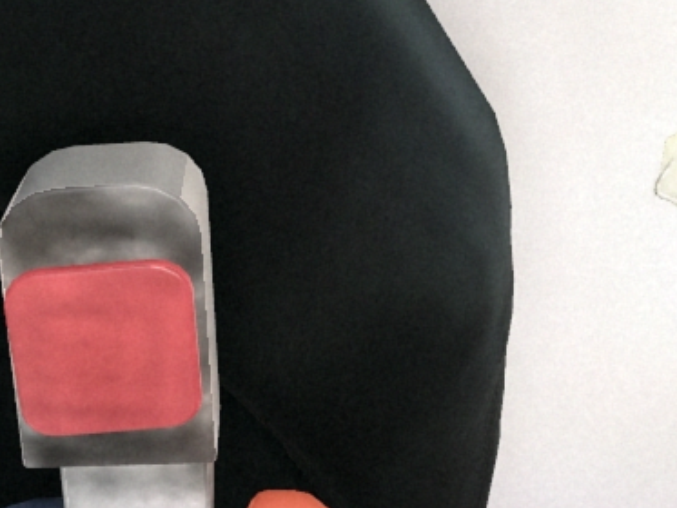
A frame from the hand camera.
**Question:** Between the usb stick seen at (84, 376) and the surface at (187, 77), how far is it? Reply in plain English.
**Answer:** Going straight from the surface at (187, 77) to the usb stick seen at (84, 376) covers 2.9 cm.

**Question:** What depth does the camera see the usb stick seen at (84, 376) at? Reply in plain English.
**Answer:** The estimated depth of the usb stick seen at (84, 376) from the camera is 6.1 cm.

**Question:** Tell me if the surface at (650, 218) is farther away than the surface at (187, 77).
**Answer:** Yes.

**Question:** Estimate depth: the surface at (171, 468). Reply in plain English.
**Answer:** From where the picture was taken, the surface at (171, 468) is about 6.9 cm away.

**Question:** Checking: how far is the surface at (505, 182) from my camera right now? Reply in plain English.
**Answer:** Seen from the camera, the surface at (505, 182) lies at a depth of 11.2 cm.

